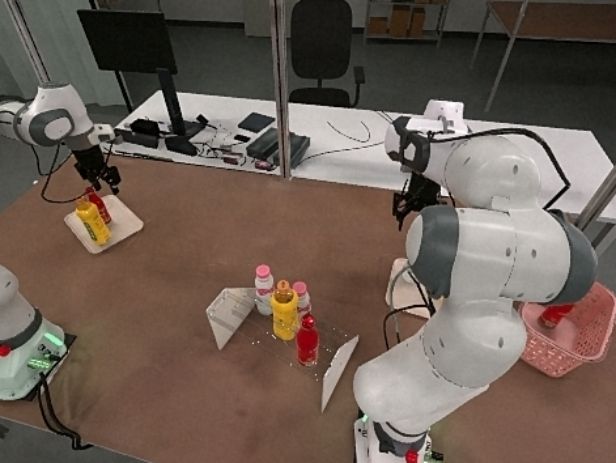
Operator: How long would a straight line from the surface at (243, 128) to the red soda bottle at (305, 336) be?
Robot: Approx. 1.51 m
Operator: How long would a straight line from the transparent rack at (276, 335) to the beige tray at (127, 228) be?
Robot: Approx. 0.88 m
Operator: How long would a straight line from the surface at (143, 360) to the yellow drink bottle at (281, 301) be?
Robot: Approx. 0.50 m
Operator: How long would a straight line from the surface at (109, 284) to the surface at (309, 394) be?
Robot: Approx. 0.79 m
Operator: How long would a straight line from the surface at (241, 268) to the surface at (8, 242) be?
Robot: Approx. 0.95 m
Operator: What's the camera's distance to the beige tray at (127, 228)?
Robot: Approx. 1.45 m
